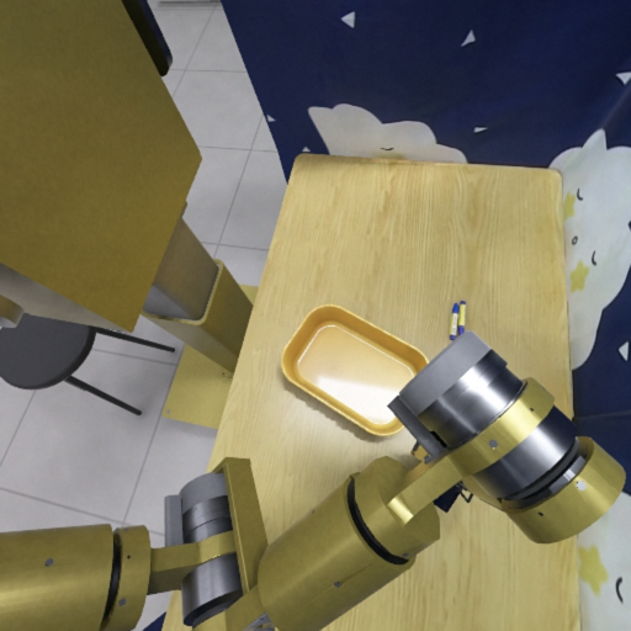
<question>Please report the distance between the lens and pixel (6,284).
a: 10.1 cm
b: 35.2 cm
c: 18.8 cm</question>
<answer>b</answer>
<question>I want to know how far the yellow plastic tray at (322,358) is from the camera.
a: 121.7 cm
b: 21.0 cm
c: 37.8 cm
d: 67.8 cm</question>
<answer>d</answer>
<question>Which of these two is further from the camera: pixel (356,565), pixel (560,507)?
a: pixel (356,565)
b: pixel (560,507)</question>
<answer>a</answer>
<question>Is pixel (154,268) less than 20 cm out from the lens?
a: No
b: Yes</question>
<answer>a</answer>
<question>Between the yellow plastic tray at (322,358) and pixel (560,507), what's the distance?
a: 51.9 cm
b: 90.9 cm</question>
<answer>a</answer>
